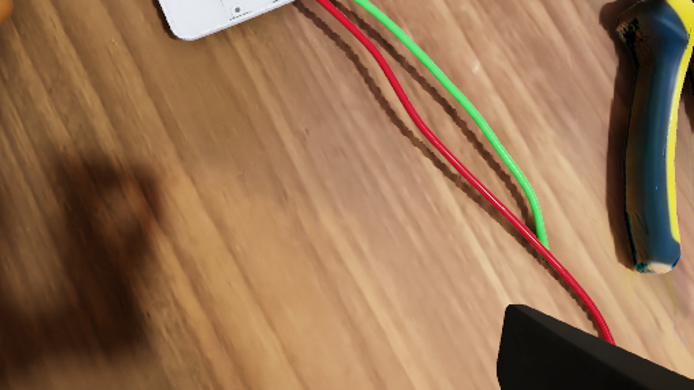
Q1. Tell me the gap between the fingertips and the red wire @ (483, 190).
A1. 0.185 m

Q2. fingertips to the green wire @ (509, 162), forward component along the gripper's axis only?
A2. 0.153 m

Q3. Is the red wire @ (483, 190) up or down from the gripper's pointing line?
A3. down

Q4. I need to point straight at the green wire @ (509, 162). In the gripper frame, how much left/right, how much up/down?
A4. 0.114 m to the right / 0.035 m down

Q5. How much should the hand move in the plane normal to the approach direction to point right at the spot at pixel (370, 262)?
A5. 0.057 m to the right / 0.077 m down

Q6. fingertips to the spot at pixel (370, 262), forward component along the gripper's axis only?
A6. 0.144 m

